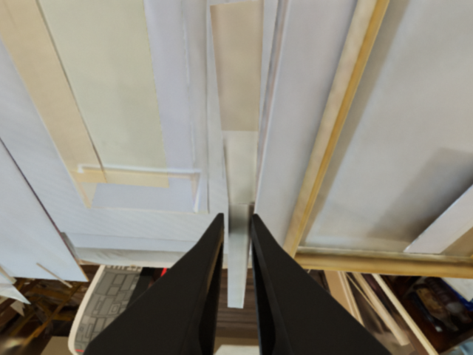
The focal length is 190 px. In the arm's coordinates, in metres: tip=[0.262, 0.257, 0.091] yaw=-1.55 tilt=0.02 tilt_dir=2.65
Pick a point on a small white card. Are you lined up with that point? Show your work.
Small white card: at (468, 206)
Going straight down, the gripper lands at: (238, 172)
Error right in the picture ~ 0.180 m
Error up in the picture ~ -0.020 m
Picture right, in the arm's axes = (cos(yaw), sin(yaw)) = (cos(-1.55), sin(-1.55)) = (0.021, -1.000)
Picture up, in the arm's axes = (-sin(yaw), cos(yaw)) = (1.000, 0.021)
Move = error right * picture right + error up * picture up = 0.180 * (0.021, -1.000) + (-0.020) * (1.000, 0.021) = (-0.016, -0.180) m
Target = tip + move = (0.262, 0.257) + (-0.016, -0.180) = (0.246, 0.077) m
Distance to move = sqrt((-0.016)**2 + (-0.180)**2) = 0.181 m
Lined up (within 0.02 m)? 0.181 >= 0.02, so no
